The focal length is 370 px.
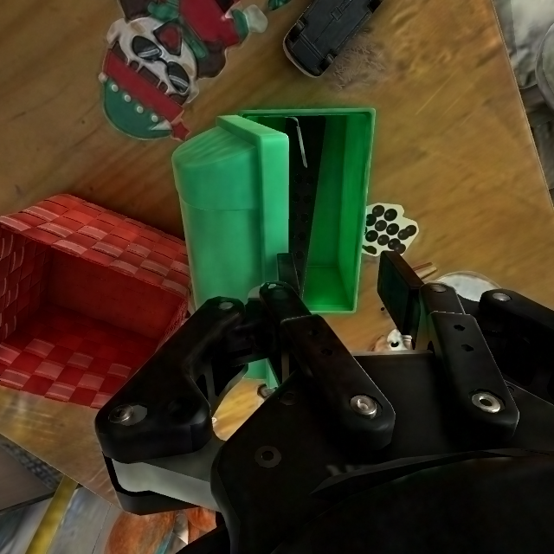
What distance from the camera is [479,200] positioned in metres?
0.298

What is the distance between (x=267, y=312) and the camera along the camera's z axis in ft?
0.388

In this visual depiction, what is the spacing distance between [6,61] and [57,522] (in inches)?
64.90

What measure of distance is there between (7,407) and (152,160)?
1.090 ft

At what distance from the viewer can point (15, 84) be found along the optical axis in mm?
252

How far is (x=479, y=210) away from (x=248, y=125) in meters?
0.224

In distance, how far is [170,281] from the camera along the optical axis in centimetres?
24.2

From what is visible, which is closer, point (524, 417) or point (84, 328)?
point (524, 417)

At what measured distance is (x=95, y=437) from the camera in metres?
0.434

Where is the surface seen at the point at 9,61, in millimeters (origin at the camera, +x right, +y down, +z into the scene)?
(-177, -143, 246)

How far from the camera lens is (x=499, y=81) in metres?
0.256

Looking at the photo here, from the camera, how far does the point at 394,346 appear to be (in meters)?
0.372

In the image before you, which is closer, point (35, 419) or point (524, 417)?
point (524, 417)

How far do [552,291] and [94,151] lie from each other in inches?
16.12

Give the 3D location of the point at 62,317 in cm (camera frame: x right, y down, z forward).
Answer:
(-19.3, 3.6, 33.3)

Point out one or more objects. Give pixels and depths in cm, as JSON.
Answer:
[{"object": "toy car", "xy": [312, 54], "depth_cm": 22.6}, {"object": "yellow bar", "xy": [51, 523], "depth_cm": 134.1}]

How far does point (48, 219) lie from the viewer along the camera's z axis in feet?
0.795

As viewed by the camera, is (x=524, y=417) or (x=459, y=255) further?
(x=459, y=255)
